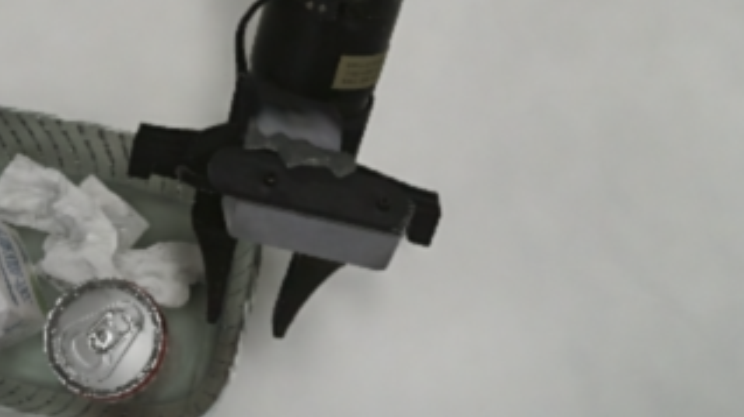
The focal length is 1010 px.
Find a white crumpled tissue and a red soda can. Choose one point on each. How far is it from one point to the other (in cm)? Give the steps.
White crumpled tissue: at (78, 259), depth ≈ 57.5 cm
Red soda can: at (89, 329), depth ≈ 46.3 cm
Gap across the image ≈ 3.1 cm
Depth gap = 57.5 - 46.3 = 11.2 cm
Distance = √(gap across the image² + depth gap²) = √(3.1² + 11.2²) = 11.6 cm
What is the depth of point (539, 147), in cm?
63.1
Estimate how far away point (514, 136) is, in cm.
63.3
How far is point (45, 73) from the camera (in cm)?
64.9
